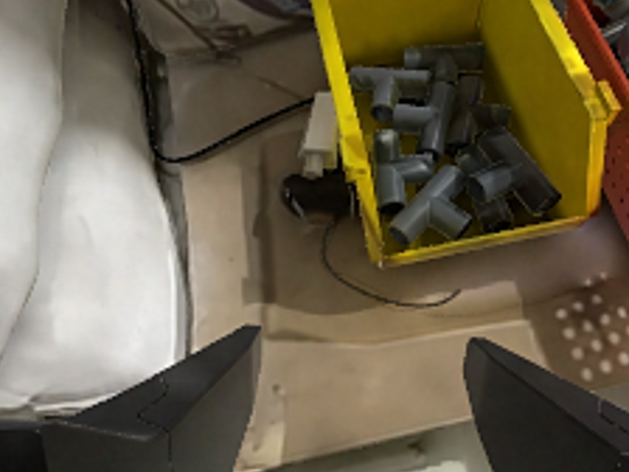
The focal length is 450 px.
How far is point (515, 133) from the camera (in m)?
0.349
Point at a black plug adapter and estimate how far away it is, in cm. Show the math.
Pixel: (335, 206)
Opposite edges: (289, 199), (353, 199)
Size in the image = 353 - 289 = 64 px
Physical size ≈ 4.8 cm
Depth = focal length × physical size / size in the image = 450 × 4.8 / 64 = 33.8 cm
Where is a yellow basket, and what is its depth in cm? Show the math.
Pixel: (537, 43)
Opposite edges: (337, 119), (586, 68)
Size in the image = √((586 - 337)² + (119 - 68)²) = 254 px
Physical size ≈ 14.7 cm
Depth = focal length × physical size / size in the image = 450 × 14.7 / 254 = 26.0 cm
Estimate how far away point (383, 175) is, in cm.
33.0
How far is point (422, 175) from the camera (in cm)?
33.1
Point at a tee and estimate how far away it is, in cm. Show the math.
Pixel: (512, 161)
Opposite edges: (480, 203), (530, 160)
Size in the image = √((530 - 480)² + (203 - 160)²) = 66 px
Physical size ≈ 4.2 cm
Depth = focal length × physical size / size in the image = 450 × 4.2 / 66 = 28.6 cm
